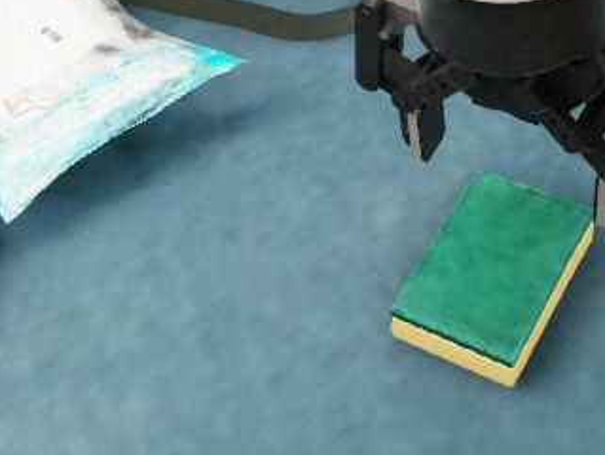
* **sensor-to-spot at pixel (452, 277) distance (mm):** 633
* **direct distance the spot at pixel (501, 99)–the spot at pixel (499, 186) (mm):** 131
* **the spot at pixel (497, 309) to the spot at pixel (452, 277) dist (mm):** 29
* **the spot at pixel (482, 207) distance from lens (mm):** 655
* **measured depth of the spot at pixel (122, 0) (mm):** 814
